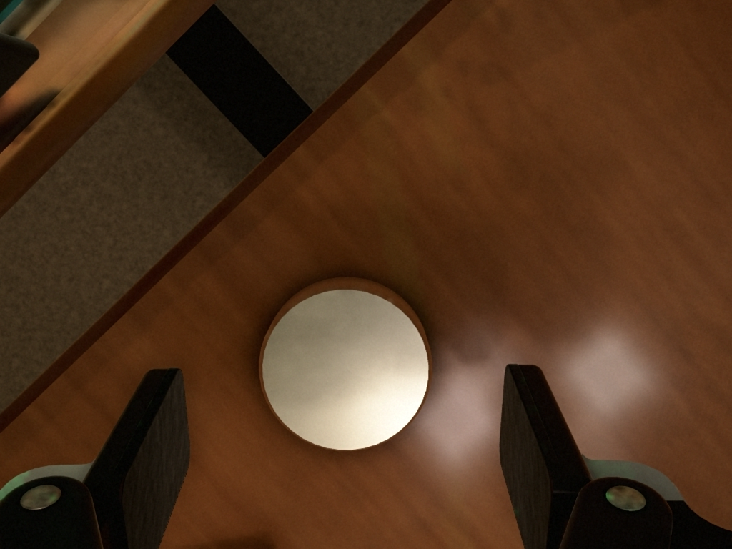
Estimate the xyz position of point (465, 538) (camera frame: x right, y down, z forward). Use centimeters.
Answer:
(2.4, 6.4, 17.8)

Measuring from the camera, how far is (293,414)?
161 millimetres

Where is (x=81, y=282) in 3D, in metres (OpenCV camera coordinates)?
(-0.359, 0.009, 0.931)

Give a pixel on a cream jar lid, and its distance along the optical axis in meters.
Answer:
[371, 372], 0.160 meters

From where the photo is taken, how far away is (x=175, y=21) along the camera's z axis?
20.0cm

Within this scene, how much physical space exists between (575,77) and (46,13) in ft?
0.404

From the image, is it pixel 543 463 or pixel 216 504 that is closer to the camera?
pixel 543 463

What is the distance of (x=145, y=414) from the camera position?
120mm

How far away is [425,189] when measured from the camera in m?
0.165

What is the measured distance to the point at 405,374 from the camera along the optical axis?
0.160 meters

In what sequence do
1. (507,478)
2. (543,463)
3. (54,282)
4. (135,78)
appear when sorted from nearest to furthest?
(543,463) < (507,478) < (135,78) < (54,282)

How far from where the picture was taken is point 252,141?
0.854 meters

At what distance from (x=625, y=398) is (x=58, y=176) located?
87.3 centimetres

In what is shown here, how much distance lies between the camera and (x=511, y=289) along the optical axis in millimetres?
168

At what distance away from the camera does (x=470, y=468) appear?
17.5cm

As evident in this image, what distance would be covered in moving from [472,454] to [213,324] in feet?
0.223

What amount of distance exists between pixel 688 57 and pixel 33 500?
151 mm
